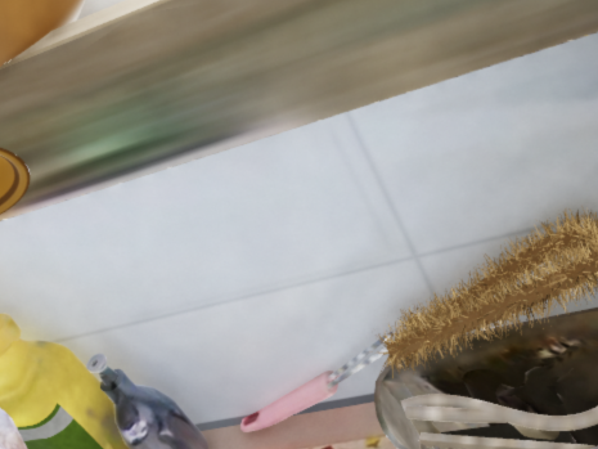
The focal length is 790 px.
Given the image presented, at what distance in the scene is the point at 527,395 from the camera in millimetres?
558

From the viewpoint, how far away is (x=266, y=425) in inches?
27.79

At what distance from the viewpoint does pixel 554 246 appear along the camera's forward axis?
1.716 feet

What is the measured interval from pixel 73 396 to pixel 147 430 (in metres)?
0.068

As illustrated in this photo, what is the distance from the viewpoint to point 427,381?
603 millimetres

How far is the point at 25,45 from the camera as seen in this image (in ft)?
1.600

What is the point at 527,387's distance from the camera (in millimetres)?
562

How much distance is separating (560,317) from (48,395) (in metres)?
0.397

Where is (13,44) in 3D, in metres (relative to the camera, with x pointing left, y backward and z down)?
(0.176, -0.477, -0.111)

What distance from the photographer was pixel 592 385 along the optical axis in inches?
21.35

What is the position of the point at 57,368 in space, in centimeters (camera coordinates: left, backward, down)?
(20.1, -65.1, 11.9)

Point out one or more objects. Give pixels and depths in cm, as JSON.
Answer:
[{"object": "pink handled long brush", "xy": [585, 246], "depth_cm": 49.9}]

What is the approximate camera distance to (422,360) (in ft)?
1.947

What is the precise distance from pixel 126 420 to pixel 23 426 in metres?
0.086
